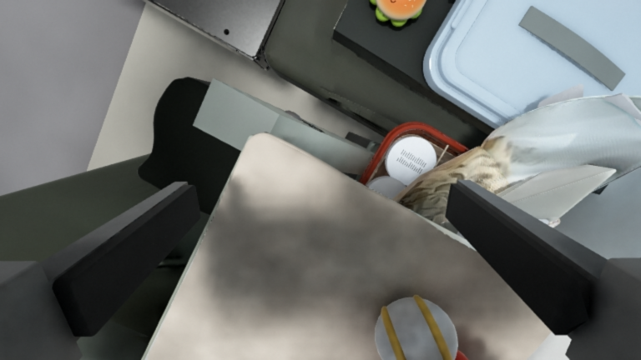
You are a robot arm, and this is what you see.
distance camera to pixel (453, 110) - 329 millimetres
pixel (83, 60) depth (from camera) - 807 millimetres
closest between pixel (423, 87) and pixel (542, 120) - pixel (542, 120)
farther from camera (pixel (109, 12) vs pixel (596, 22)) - pixel (109, 12)
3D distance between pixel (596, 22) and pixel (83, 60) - 1172 millimetres
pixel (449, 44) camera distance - 270 millimetres
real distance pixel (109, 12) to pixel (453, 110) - 1004 millimetres
